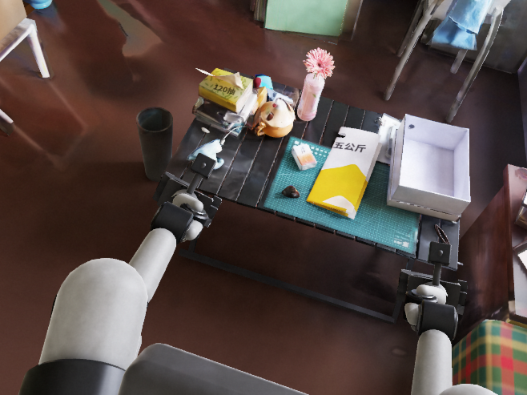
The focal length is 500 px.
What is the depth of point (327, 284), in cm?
179.6
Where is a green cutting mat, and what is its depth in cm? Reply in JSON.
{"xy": [404, 224], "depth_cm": 143.3}
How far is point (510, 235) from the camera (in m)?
1.48
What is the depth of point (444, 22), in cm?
213.2
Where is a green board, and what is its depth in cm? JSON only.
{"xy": [322, 10], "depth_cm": 259.0}
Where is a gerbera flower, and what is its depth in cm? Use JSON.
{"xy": [320, 67], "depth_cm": 148.5}
